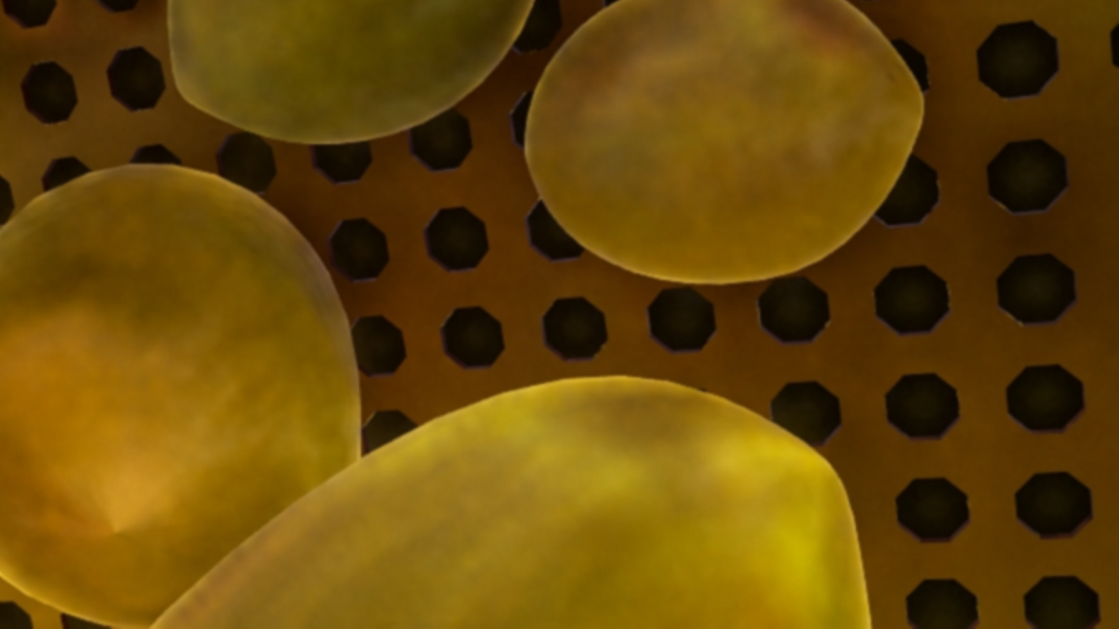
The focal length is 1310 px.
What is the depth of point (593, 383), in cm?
10.1
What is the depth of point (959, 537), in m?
0.226
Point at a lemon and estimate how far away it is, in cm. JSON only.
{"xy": [692, 96], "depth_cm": 17.6}
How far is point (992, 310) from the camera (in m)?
0.216
